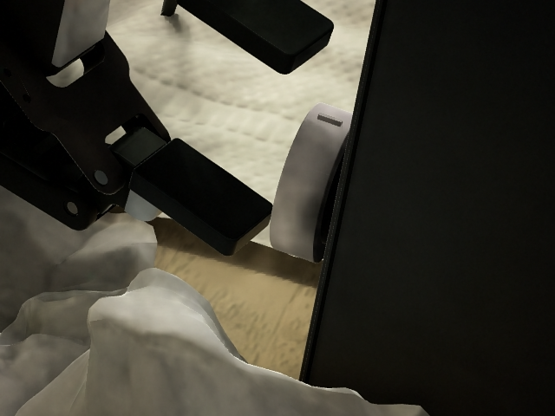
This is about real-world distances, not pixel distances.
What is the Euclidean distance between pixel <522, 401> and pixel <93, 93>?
15.3 cm

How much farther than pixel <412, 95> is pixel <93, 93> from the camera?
9.3 cm

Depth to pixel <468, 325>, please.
58.1 cm

